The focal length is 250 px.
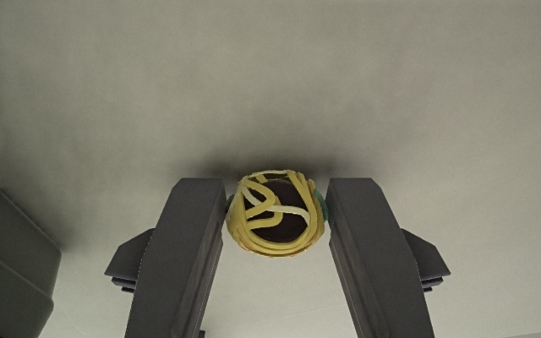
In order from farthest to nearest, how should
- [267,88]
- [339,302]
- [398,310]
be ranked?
[339,302] → [267,88] → [398,310]

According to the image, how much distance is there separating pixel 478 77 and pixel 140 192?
13.0 centimetres

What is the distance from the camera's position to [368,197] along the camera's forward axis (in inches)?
3.18

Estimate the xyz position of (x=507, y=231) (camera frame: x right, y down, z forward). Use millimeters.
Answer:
(126, 33, 130)

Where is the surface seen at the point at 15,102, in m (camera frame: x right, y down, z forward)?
(-0.082, -0.021, 0.079)

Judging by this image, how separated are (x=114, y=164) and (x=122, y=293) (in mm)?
118

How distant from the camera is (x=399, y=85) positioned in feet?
0.257

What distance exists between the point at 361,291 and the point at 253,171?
5.6 centimetres

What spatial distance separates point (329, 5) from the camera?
0.064 meters

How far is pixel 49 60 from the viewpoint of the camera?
0.071 metres

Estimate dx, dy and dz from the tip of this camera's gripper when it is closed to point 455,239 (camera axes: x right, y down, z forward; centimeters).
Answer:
(9.9, 2.7, 3.8)

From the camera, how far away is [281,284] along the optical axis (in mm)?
162

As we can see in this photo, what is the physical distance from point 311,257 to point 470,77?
0.110 meters

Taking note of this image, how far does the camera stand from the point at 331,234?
0.291ft

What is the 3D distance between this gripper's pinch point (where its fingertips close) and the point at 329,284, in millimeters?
101

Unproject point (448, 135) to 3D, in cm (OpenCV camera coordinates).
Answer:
(6.6, -1.2, 9.1)

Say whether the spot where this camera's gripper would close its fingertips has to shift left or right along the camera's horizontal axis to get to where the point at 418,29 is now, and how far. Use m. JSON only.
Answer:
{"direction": "right", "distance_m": 0.039}

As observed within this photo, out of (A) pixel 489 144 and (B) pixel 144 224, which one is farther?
(B) pixel 144 224

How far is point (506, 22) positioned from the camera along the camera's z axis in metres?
0.068

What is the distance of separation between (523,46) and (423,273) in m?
0.073

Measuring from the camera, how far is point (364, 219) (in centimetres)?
7.4

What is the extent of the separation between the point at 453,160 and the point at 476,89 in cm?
3.0

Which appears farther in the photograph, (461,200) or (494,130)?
(461,200)

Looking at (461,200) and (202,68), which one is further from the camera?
(461,200)

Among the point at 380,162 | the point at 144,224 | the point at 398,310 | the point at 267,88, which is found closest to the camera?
the point at 398,310

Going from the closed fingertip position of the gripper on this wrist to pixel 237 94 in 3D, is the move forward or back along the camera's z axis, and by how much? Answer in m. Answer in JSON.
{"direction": "back", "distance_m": 0.017}

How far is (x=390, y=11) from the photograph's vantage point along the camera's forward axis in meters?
0.065
